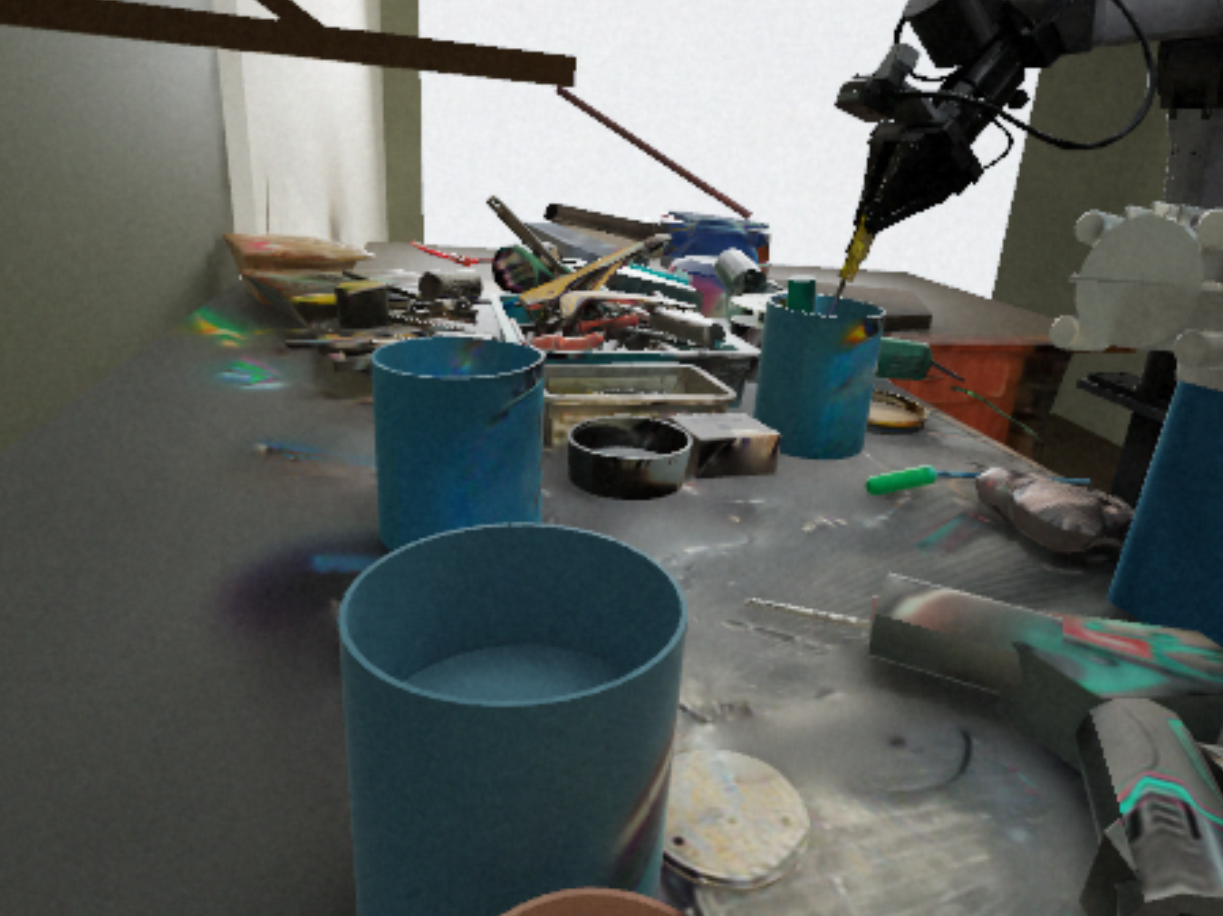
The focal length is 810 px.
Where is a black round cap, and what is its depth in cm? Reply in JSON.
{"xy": [629, 447], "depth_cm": 69.6}
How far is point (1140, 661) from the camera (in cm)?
39.4
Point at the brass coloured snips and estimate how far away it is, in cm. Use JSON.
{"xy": [572, 292], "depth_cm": 97.0}
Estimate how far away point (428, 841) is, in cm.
22.3
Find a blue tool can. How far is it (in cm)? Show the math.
Location: (843, 349)
Edges: (758, 367), (872, 386)
Size in the image = sqrt((872 - 758)^2 + (386 - 367)^2) = 116 px
Real size: about 10.3 cm
Distance from the camera = focal length * real size / size in the image = 810 * 10.3 / 116 = 71.9 cm
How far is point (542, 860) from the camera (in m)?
0.226
